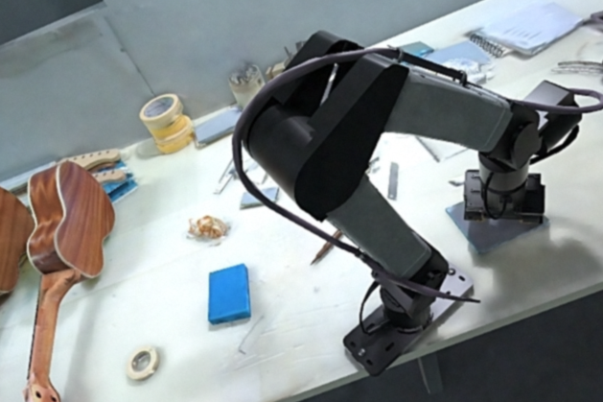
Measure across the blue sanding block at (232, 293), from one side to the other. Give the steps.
Actual size ≈ 7.1 cm
Edge pixels: (209, 295), (249, 292)
Apparent size = √((249 − 209)² + (295 − 292)²) = 40 px
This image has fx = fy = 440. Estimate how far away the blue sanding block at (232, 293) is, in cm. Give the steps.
Depth = focal length × actual size ÷ apparent size = 440 × 7.1 ÷ 40 = 78.1 cm
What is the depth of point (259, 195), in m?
0.41
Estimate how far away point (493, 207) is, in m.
0.60
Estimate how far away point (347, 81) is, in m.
0.31
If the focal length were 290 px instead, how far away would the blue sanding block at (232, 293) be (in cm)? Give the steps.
Depth = focal length × actual size ÷ apparent size = 290 × 7.1 ÷ 40 = 51.5 cm
